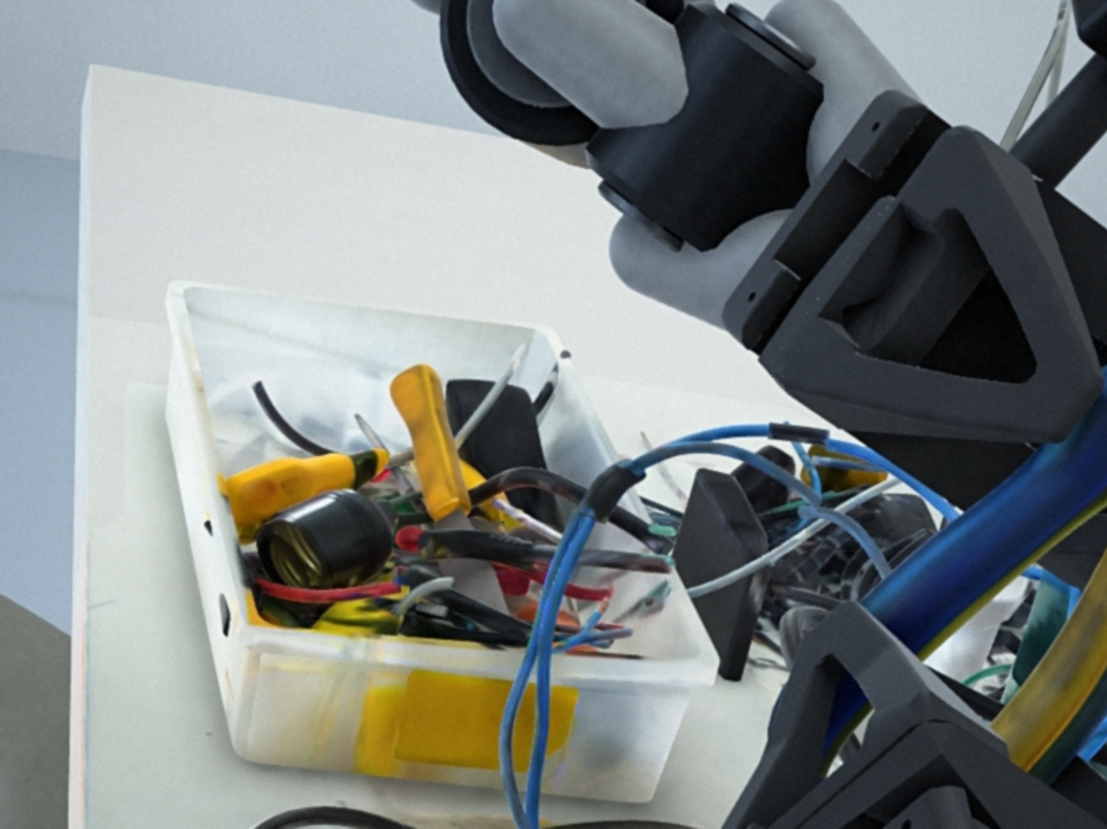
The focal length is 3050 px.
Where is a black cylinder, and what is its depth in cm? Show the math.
Location: (310, 543)
Opposite edges: (256, 539), (393, 539)
Apparent size = 393 - 256 = 137 px
Real size: about 4.7 cm
Distance from the camera = focal length * real size / apparent size = 3050 * 4.7 / 137 = 104.6 cm
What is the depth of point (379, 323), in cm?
116.8
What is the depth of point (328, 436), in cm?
116.8
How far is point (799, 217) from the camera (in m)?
0.658
